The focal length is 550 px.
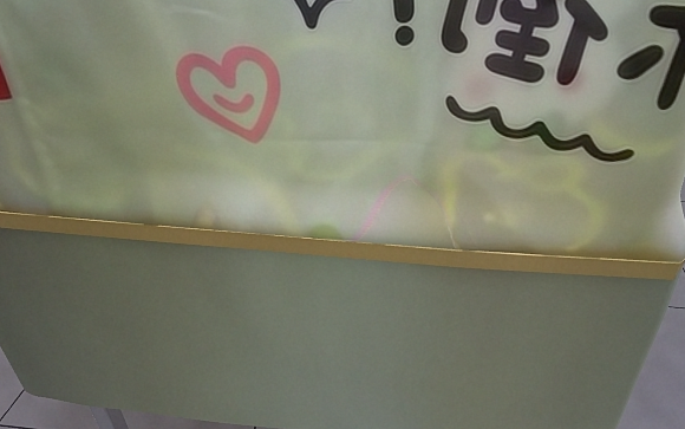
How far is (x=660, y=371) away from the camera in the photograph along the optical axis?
137.4cm

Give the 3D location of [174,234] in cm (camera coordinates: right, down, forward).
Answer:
(-21.1, 2.5, 70.5)

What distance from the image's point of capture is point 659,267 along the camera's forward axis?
61.6 centimetres

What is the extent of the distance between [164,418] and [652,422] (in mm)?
1158

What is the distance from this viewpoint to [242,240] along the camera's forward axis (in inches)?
27.22

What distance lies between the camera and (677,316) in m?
1.529

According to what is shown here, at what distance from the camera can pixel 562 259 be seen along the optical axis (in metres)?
0.627

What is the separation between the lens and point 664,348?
143.6 cm

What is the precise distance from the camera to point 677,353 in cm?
141.8

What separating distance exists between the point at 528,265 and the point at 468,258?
7.2cm

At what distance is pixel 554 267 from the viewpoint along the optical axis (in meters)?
0.636

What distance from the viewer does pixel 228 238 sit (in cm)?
69.3

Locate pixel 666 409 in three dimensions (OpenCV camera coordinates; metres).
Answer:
(0.789, 0.475, 1.283)

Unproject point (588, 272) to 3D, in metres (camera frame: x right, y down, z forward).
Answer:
(0.294, 0.069, 0.633)

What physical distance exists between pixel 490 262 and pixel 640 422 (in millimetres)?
922

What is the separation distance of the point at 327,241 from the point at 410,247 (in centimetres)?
10.1
